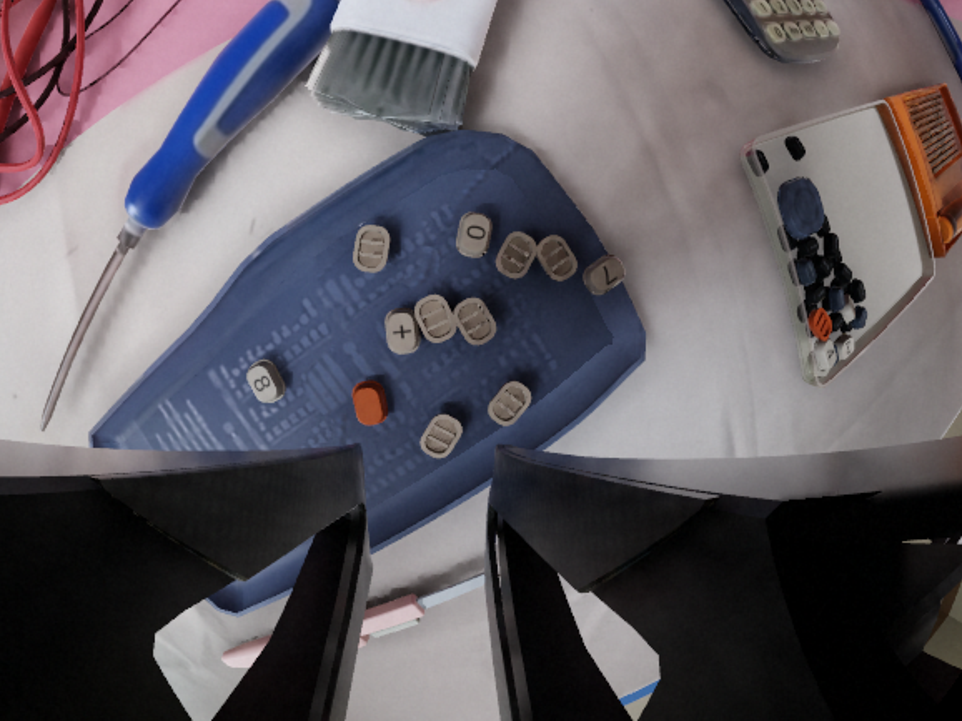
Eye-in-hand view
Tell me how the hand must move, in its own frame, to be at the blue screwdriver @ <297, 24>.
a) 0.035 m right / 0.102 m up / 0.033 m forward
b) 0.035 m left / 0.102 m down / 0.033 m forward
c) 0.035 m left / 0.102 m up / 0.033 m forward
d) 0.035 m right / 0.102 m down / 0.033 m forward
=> c) 0.035 m left / 0.102 m up / 0.033 m forward
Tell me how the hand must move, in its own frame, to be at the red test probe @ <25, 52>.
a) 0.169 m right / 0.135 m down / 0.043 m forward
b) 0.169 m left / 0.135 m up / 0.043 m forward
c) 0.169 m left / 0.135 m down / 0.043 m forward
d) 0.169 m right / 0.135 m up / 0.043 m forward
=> b) 0.169 m left / 0.135 m up / 0.043 m forward
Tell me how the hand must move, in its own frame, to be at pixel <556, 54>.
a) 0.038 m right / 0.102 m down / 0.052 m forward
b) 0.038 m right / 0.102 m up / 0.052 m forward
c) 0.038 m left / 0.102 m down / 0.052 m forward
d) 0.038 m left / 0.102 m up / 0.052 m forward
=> b) 0.038 m right / 0.102 m up / 0.052 m forward
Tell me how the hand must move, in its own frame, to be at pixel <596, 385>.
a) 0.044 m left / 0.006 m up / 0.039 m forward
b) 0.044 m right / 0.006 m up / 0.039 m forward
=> b) 0.044 m right / 0.006 m up / 0.039 m forward
